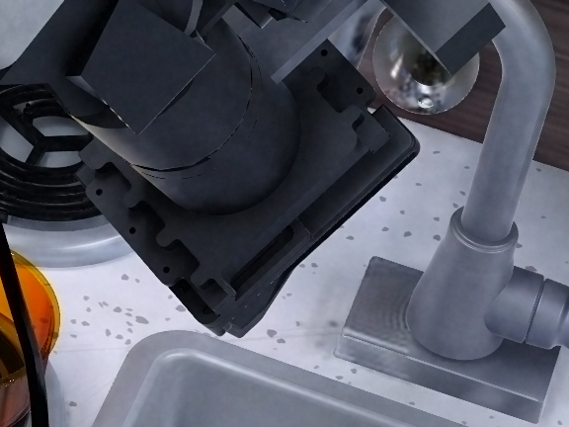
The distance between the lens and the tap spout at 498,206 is 120.4 cm.
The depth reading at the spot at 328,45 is 104.1 cm.
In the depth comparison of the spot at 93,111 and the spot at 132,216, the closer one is the spot at 93,111.
